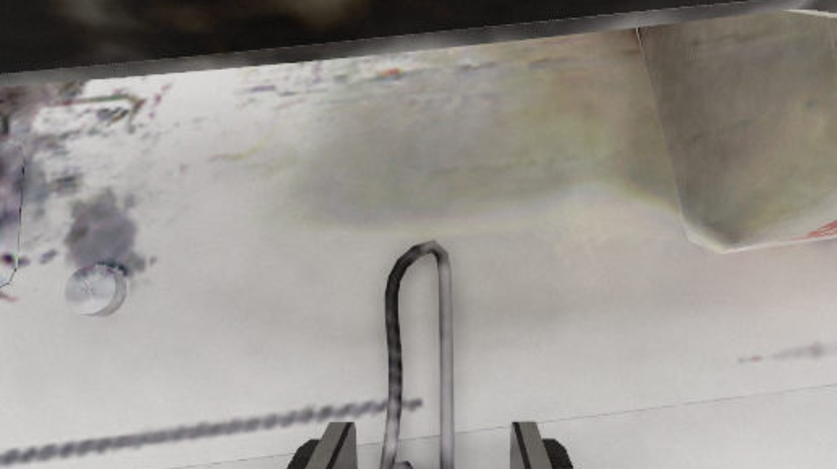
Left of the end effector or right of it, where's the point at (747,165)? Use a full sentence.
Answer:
With respect to the fingers, the point at (747,165) is located on the right.
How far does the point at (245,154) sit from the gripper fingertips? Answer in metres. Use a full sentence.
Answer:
The distance from the fingertips to the point at (245,154) is 0.147 m.
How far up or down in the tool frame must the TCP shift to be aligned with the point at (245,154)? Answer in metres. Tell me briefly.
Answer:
It's 0.087 m up.
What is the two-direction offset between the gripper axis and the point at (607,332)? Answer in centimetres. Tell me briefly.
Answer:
Go 6.4 cm to the right and 2.1 cm up.
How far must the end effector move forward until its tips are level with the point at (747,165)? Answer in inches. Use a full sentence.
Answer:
The fingertips would come level with the point at (747,165) after a forward move of 1.0 in.
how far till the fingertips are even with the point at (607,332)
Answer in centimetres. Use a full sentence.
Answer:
The forward distance from the fingertips along the approach axis to the point at (607,332) is 5.5 cm.
